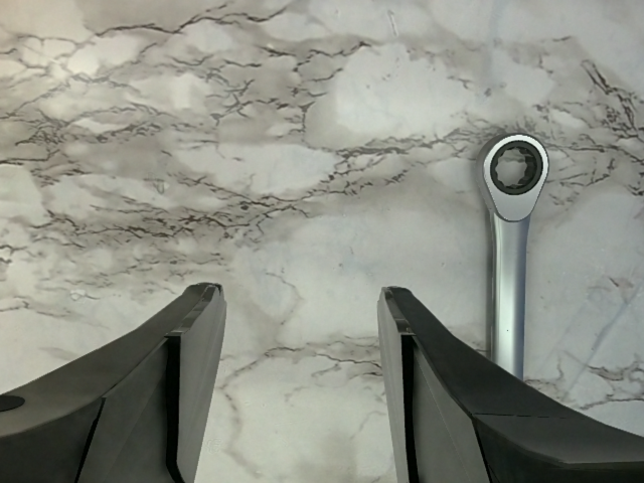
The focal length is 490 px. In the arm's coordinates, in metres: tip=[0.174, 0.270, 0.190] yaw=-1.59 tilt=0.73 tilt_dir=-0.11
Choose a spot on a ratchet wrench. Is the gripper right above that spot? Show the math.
Ratchet wrench: pixel (511, 230)
Spot straight below the gripper: (294, 216)
Offset right in the image ≈ 0.107 m
Offset up in the image ≈ -0.005 m
Image right, in the arm's axes = (cos(yaw), sin(yaw)) = (cos(-1.59), sin(-1.59)) = (-0.019, -1.000)
Image up, in the arm's axes = (-sin(yaw), cos(yaw)) = (1.000, -0.019)
Move = offset right × image right + offset up × image up = 0.107 × (-0.019, -1.000) + (-0.005) × (1.000, -0.019) = (-0.007, -0.107) m
New position = tip + move = (0.174, 0.270) + (-0.007, -0.107) = (0.167, 0.163) m
Distance to move = √((-0.007)² + (-0.107)²) = 0.107 m
Lined up (within 0.02 m)? 0.107 ≥ 0.02, so no
